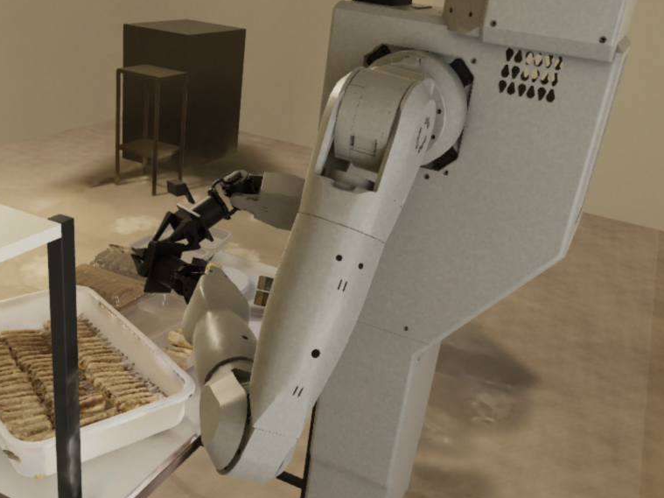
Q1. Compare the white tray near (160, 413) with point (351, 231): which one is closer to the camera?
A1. point (351, 231)

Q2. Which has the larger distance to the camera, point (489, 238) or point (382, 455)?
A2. point (382, 455)

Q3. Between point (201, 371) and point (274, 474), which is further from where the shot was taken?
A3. point (201, 371)

